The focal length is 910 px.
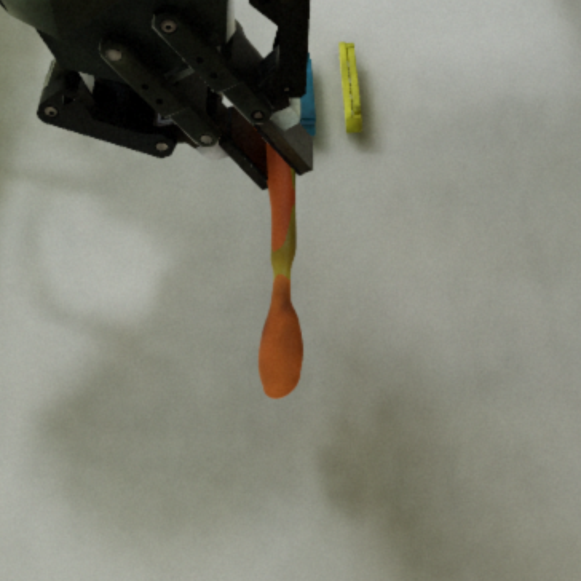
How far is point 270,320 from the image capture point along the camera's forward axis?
35.4 cm

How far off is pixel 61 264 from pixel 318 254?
130 millimetres

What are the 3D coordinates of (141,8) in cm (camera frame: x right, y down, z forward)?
(-5.5, -10.3, 32.6)

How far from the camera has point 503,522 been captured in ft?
1.232

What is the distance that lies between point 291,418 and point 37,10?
0.203 m

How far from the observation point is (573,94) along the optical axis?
20.27 inches

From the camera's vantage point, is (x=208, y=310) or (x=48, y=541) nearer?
(x=48, y=541)

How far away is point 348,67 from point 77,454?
0.899 feet

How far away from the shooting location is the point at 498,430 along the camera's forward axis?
0.399 meters

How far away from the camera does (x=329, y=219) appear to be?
18.46 inches

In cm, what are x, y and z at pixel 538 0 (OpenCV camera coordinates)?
(15.8, -18.4, 56.5)

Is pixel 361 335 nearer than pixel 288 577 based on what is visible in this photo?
No

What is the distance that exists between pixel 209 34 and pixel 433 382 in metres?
0.184

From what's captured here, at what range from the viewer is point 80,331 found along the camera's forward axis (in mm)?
435

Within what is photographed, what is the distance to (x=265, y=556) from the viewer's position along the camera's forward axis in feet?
1.218

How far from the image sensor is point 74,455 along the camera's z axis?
15.70 inches

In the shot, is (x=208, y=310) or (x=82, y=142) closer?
(x=208, y=310)
